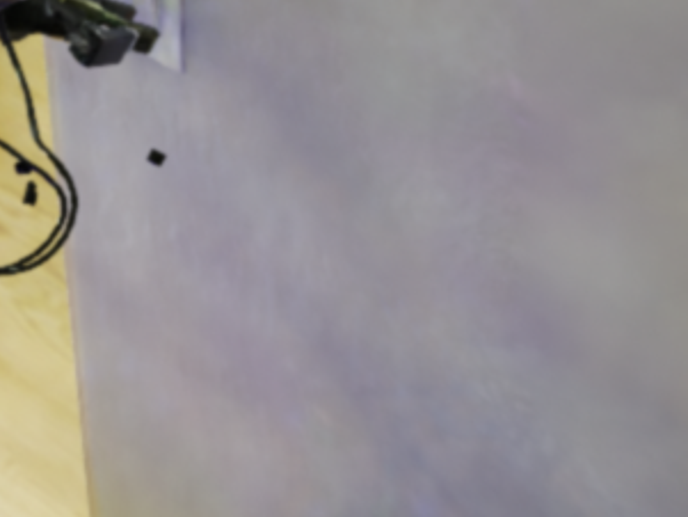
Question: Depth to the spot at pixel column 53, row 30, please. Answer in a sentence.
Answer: The depth is 1.59 m.

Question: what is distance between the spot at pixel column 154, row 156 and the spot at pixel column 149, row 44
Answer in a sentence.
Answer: I get 0.19 m.

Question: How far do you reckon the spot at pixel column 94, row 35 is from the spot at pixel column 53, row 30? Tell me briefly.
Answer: approx 0.03 m

